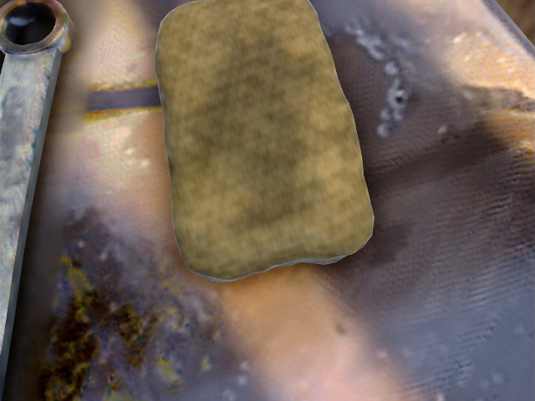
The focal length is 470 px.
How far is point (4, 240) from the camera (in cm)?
15.2
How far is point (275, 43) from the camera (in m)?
0.17
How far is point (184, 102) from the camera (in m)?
0.16
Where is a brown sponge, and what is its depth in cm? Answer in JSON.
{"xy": [244, 174], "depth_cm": 14.9}
